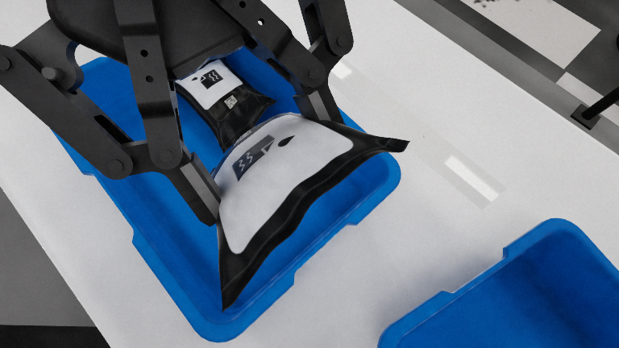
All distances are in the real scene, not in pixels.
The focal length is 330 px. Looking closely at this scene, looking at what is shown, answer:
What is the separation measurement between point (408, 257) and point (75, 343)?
0.811 m

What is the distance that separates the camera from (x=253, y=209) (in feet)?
0.423

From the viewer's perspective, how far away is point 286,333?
1.063 feet

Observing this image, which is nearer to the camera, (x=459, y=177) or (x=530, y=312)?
(x=530, y=312)

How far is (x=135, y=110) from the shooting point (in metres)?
0.415

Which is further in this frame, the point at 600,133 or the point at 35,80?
the point at 600,133

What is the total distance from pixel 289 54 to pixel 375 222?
280mm

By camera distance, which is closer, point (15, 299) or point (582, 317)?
point (582, 317)

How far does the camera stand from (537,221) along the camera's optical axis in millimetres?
400

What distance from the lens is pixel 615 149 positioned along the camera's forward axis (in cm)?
143.2

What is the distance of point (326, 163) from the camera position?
12.6 centimetres

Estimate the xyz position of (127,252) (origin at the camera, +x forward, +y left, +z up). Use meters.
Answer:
(0.345, 0.192, -0.083)

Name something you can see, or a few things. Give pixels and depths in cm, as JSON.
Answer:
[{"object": "package", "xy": [261, 161], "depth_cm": 13.8}]

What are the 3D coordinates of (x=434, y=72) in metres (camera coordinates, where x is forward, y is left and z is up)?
(0.494, -0.190, 0.153)

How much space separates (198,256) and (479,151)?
37.9 cm

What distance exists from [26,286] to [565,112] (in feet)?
7.403

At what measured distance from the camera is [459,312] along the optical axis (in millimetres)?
342

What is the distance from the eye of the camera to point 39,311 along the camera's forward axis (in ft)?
3.428
